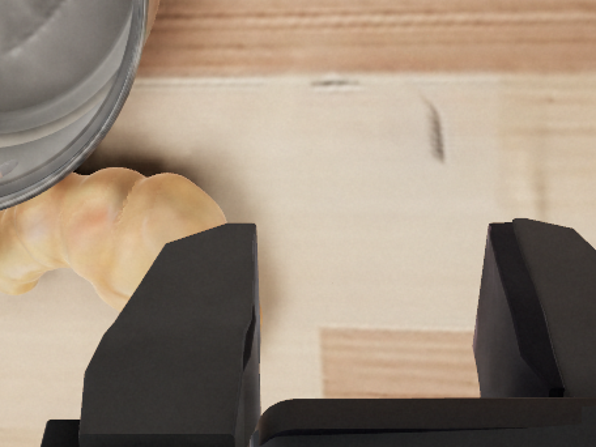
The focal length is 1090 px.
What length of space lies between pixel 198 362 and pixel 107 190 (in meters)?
0.112

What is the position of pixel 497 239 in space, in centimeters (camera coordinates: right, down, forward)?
(2.5, 0.2, 13.6)

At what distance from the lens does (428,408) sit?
75mm

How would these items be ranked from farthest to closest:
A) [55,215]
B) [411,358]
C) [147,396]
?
[411,358]
[55,215]
[147,396]

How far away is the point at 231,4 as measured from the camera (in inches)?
8.53

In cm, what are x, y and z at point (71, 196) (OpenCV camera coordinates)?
(-4.6, -0.5, 22.0)

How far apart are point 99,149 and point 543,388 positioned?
0.475ft

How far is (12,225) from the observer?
22.6 cm

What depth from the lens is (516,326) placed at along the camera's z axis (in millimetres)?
117

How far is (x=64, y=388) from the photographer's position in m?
0.262

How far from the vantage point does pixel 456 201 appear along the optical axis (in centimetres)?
22.7

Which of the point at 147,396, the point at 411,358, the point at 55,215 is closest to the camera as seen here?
the point at 147,396

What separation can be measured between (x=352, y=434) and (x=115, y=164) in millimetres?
169

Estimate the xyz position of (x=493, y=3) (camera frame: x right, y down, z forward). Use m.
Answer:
(0.037, -0.042, 0.209)

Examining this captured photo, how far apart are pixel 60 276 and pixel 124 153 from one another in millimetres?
35

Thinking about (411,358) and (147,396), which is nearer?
(147,396)

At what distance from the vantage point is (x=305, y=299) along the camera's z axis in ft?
0.795

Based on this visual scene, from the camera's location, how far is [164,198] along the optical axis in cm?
21.6

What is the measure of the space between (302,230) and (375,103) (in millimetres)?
33

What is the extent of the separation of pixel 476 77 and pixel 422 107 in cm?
1.2

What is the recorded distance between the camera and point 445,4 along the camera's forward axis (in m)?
0.211

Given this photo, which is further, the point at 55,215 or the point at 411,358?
the point at 411,358
